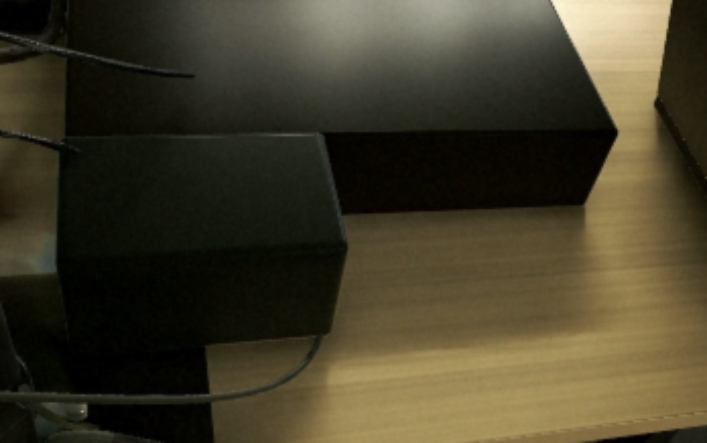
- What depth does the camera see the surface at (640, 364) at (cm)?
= 68.5
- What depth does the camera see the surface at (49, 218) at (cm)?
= 71.2
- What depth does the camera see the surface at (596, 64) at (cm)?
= 93.3
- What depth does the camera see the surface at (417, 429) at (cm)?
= 62.7
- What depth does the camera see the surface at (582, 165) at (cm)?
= 74.7
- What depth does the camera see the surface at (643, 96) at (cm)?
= 90.7
